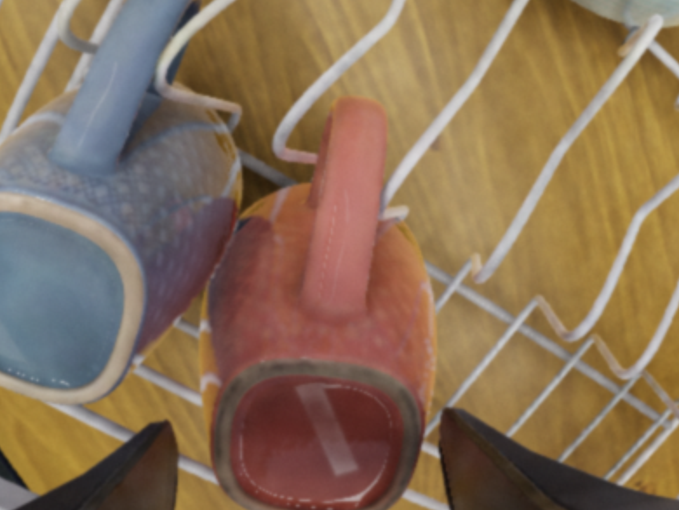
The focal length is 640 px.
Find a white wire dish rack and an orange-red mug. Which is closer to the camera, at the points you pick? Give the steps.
White wire dish rack: pixel (631, 44), depth ≈ 15.9 cm
Orange-red mug: pixel (352, 293), depth ≈ 13.2 cm
Comparison: 13.2 < 15.9
Closer: orange-red mug
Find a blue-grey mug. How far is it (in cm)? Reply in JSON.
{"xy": [82, 253], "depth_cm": 11.0}
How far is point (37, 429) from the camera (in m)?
0.262
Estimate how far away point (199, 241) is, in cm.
13.8
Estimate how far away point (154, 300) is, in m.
0.118
